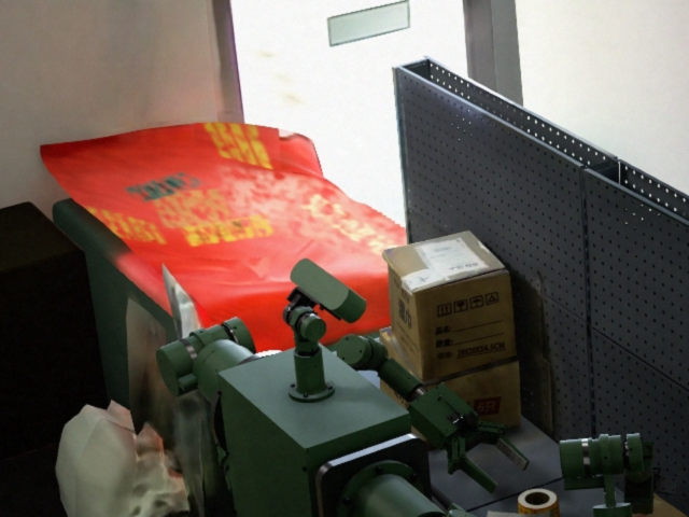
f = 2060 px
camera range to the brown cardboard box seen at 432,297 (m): 3.7
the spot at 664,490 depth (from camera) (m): 3.1
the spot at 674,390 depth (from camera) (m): 3.4
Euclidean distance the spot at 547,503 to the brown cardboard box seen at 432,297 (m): 0.4
